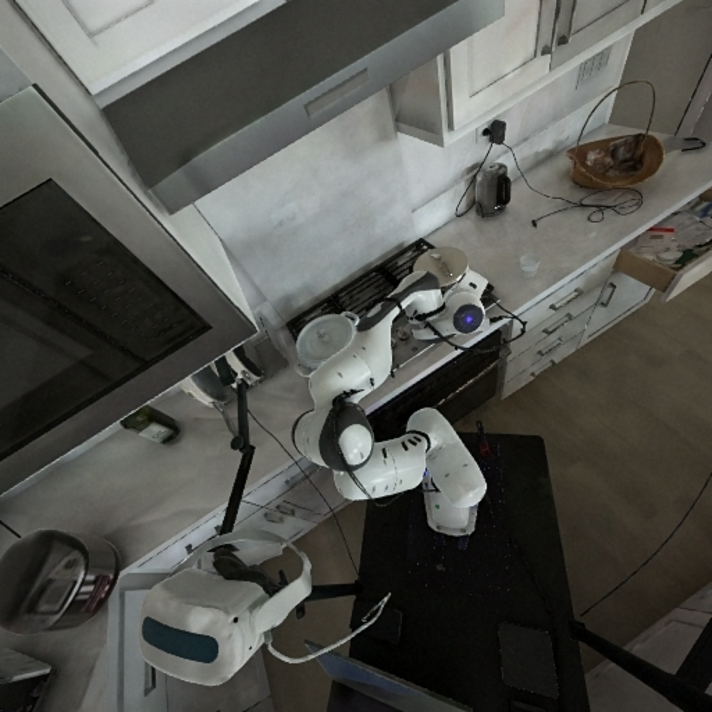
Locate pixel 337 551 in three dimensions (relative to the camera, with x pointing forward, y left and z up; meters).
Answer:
(1.742, 0.105, -1.097)

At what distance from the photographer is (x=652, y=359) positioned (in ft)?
5.841

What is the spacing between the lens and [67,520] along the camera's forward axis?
4.113 ft

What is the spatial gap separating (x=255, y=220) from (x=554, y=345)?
1.539 m

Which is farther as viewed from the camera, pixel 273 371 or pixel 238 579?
pixel 273 371

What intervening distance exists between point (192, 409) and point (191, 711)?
3.439ft

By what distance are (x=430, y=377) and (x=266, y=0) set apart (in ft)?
3.552

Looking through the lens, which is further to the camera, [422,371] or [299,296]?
[299,296]

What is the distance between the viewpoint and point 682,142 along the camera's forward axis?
1.348 meters

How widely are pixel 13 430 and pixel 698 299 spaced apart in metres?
3.081

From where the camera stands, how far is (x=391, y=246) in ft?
4.877

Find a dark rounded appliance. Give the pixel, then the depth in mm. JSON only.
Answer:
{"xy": [36, 591], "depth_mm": 913}

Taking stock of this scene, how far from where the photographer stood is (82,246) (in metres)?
0.482

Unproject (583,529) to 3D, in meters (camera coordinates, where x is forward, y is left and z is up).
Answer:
(1.471, -1.078, -0.821)

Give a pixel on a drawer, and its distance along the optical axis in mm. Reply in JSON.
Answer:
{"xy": [565, 335], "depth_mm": 1591}

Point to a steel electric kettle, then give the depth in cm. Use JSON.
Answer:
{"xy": [488, 191], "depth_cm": 137.3}

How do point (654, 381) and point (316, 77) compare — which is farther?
point (654, 381)

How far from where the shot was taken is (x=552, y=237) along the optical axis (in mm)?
1282

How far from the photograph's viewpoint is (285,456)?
1.108 meters

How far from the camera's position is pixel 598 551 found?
1.412 m
